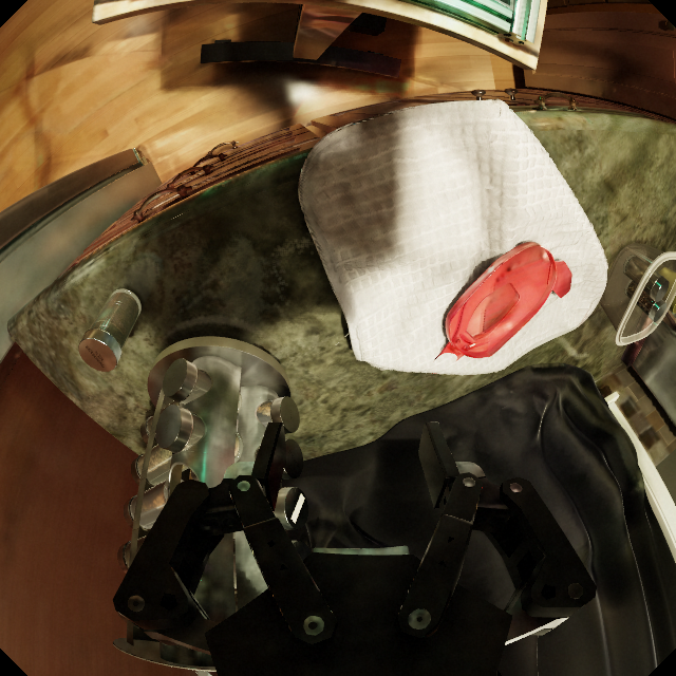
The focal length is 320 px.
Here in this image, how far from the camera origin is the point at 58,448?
1.061 ft

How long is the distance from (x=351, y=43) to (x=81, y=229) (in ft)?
3.323

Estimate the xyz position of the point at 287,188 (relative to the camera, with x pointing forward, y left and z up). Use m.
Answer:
(0.260, 0.045, 0.134)

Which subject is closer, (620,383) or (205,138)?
(620,383)

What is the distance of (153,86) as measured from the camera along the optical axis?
0.719 metres

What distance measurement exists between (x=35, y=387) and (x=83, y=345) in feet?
0.796

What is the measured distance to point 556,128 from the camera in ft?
0.774

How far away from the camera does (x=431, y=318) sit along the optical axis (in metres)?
0.357

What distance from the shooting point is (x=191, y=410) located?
28.1 centimetres

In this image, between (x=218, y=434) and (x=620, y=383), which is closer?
(x=218, y=434)

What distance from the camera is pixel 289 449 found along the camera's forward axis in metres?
0.317

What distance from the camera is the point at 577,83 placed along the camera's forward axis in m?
0.556

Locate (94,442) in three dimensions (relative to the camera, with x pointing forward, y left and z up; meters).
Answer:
(0.404, 0.412, -0.176)

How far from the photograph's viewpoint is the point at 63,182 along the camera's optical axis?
0.451 m

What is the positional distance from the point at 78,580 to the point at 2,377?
0.304 metres

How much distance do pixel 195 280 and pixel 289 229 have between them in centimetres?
11.2

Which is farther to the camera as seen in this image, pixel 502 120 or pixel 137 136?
pixel 137 136
